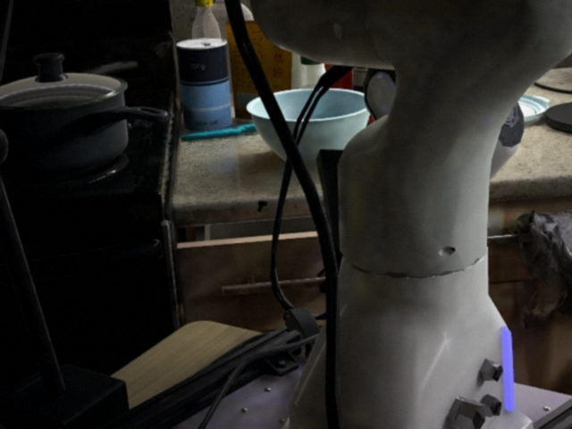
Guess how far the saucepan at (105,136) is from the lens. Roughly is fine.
About 1.18m
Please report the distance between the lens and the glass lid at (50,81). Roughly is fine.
About 1.19m
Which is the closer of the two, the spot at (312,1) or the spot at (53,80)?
The spot at (312,1)
